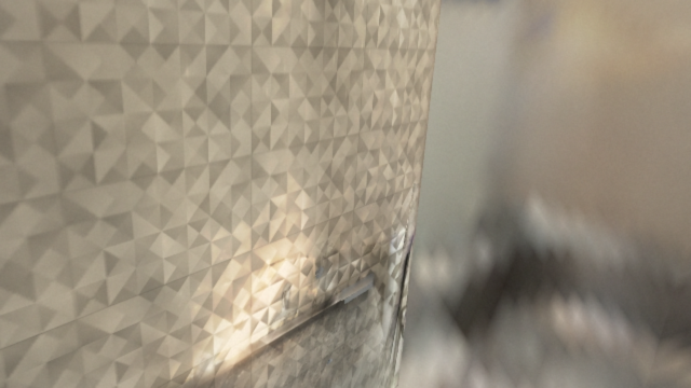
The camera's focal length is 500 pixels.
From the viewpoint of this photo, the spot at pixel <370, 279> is 2.4 m away.
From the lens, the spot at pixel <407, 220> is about 2.6 m away.
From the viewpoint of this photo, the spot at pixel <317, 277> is 2.1 m away.
